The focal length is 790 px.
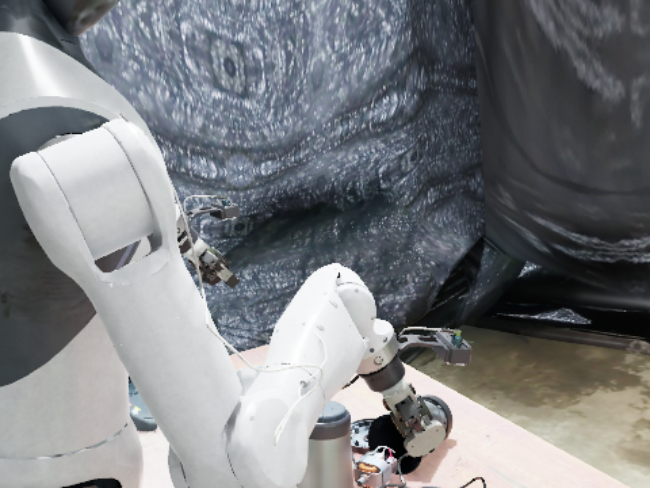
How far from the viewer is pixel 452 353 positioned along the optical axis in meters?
1.080

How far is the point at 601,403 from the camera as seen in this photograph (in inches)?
113.23

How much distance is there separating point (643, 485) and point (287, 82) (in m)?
1.695

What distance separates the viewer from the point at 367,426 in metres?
1.401

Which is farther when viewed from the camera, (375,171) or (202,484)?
(375,171)

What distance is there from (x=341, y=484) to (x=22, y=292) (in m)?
0.542

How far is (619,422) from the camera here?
2.731m

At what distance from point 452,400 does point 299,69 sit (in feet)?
4.993

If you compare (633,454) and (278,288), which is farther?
(278,288)

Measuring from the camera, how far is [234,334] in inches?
108.79

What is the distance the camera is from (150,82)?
2.435 meters

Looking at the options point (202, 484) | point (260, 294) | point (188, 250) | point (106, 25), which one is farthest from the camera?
point (260, 294)

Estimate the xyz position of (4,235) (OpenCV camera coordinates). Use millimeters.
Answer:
(-326, -9, 816)

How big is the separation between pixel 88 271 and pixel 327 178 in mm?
2110

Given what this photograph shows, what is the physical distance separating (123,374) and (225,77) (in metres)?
1.672

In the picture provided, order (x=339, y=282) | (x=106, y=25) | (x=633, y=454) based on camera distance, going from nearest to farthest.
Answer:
(x=339, y=282), (x=106, y=25), (x=633, y=454)

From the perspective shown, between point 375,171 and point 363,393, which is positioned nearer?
point 363,393

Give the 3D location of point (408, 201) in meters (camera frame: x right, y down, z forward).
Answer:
(0.318, -0.163, 3.001)

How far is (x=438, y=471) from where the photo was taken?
4.092 feet

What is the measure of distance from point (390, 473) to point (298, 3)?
1.837m

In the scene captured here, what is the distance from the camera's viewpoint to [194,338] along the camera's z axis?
72.7cm

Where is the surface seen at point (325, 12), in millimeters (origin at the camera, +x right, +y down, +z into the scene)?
(3, -784, 2682)

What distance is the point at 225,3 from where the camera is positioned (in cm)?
246.4
